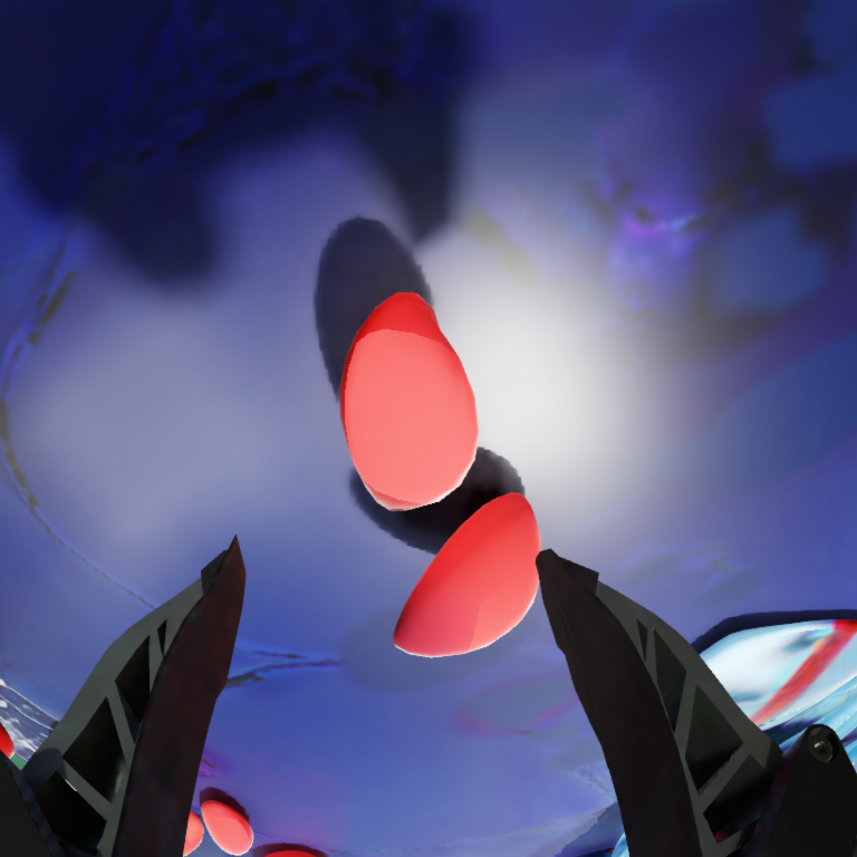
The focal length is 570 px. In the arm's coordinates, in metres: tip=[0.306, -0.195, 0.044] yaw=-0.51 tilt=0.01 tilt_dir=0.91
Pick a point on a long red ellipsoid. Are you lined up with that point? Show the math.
Long red ellipsoid: at (221, 822)
Going straight down, the gripper lands at: (399, 446)
Offset right in the picture ~ -0.129 m
Offset up in the picture ~ -0.365 m
Picture right, in the arm's axes = (cos(yaw), sin(yaw)) = (cos(-0.51), sin(-0.51)) = (0.873, -0.488)
Picture up, in the arm's axes = (-sin(yaw), cos(yaw)) = (0.488, 0.873)
Move = offset right * picture right + offset up * picture up = -0.129 * (0.873, -0.488) + (-0.365) * (0.488, 0.873) = (-0.291, -0.256) m
Goal = tip + move = (0.306, -0.195) + (-0.291, -0.256) = (0.015, -0.451) m
Distance to move = sqrt((-0.291)**2 + (-0.256)**2) = 0.388 m
Lined up (within 0.02 m)? 0.388 >= 0.02, so no
